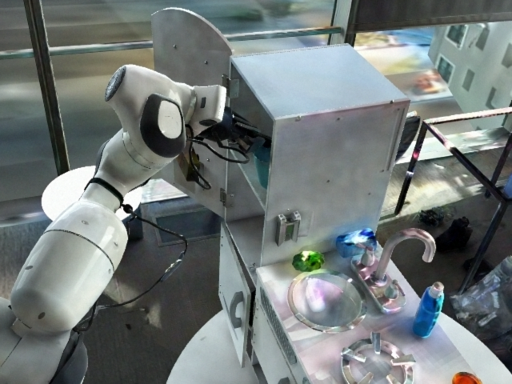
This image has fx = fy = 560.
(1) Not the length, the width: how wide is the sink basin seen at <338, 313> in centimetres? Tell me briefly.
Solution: 16.7 centimeters wide.
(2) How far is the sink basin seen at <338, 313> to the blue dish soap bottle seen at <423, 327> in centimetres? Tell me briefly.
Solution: Just about 19.8 centimeters.
